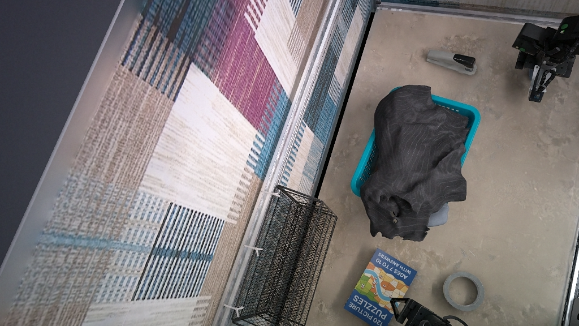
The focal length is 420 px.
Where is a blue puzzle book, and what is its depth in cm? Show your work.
Location: (380, 284)
Edges: (363, 320), (397, 259)
Span in the image = sqrt((397 - 363)**2 + (320 - 259)**2) = 70 px
Physical span ~ 19.4 cm
Depth = focal length * physical span / span in the image = 420 * 19.4 / 70 = 116.4 cm
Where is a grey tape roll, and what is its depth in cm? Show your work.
Location: (471, 307)
Edges: (443, 291), (484, 291)
Span in the image = 484 - 443 = 41 px
Physical span ~ 10.2 cm
Depth = focal length * physical span / span in the image = 420 * 10.2 / 41 = 104.5 cm
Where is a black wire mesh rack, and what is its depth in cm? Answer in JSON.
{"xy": [243, 318], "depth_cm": 97.8}
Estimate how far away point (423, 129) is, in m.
1.16
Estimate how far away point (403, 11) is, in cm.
143.2
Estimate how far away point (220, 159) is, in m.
0.77
